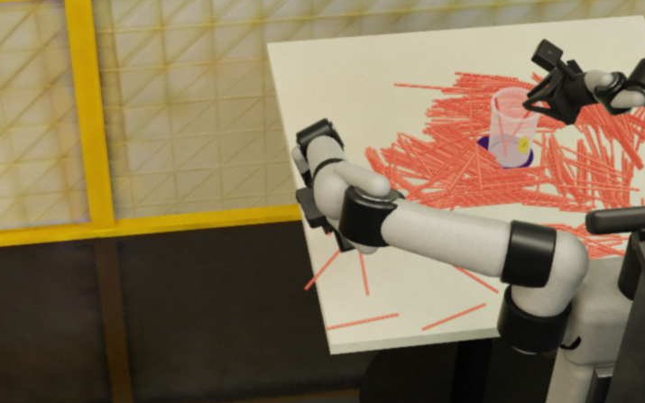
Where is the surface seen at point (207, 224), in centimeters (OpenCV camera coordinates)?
(-28.9, 5.9, 350.7)

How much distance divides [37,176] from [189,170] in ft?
1.199

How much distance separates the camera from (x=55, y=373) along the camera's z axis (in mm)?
3171

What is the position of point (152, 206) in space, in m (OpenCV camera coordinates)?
(-0.425, 0.013, 3.487)

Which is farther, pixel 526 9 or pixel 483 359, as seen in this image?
pixel 526 9

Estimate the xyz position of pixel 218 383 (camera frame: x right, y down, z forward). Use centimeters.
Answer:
(-23.5, 41.2, 316.5)

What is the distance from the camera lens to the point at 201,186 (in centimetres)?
346.4

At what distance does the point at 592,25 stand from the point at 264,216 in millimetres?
1016

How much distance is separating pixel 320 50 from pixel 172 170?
2.376 ft

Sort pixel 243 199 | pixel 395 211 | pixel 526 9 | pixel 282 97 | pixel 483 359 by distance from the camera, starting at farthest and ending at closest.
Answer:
pixel 243 199 > pixel 526 9 > pixel 483 359 > pixel 282 97 > pixel 395 211

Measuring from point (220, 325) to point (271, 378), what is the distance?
196 mm

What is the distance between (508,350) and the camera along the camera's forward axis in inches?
127.81

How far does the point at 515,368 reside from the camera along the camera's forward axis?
3.205 m

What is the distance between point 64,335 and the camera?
3.251 metres

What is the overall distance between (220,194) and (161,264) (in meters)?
0.234

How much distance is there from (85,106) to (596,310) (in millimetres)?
1602

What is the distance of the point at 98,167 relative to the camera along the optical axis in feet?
10.916

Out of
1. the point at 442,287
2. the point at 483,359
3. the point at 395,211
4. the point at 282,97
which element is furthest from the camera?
the point at 483,359

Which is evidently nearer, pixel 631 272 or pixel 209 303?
pixel 631 272

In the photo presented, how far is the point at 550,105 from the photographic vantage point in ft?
7.879

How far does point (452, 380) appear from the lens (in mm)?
3089

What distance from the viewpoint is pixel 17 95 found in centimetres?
317.7
